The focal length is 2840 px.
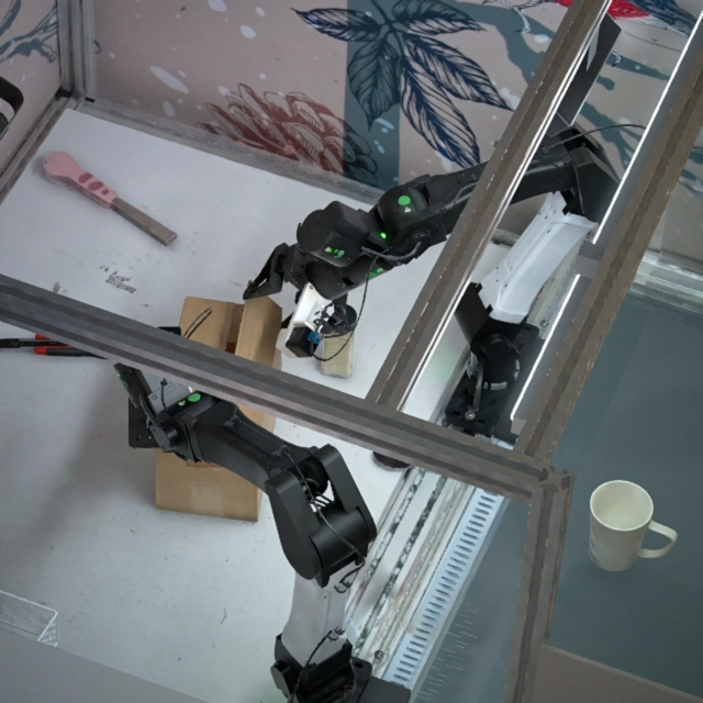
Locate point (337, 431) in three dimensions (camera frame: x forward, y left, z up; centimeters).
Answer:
(251.6, 1.2, -7.1)

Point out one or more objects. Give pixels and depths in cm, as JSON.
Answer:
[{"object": "white wire mesh basket", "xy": [45, 629], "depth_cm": 311.3}, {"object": "white mug", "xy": [621, 548], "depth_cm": 360.1}]

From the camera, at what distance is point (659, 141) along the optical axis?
9.001 feet

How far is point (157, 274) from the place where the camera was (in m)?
3.96

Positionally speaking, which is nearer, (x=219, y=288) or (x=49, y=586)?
(x=49, y=586)

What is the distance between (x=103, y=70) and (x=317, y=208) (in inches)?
16.25

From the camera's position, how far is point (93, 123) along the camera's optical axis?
4147mm

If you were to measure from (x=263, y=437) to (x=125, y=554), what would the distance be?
49.1 centimetres

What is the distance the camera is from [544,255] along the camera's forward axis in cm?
365.1

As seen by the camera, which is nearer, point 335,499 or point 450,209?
point 335,499

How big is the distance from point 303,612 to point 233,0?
3.471 ft

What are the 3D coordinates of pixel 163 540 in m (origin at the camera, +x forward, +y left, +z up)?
(3.653, 0.243, -0.244)

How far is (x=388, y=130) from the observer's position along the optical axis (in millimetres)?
4046

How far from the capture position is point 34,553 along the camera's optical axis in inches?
143.01

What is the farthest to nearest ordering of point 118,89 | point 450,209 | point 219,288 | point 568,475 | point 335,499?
1. point 118,89
2. point 219,288
3. point 450,209
4. point 335,499
5. point 568,475

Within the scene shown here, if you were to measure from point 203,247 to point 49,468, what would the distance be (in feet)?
1.46

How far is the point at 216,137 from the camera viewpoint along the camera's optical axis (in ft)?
13.84

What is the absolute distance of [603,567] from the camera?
3642 millimetres
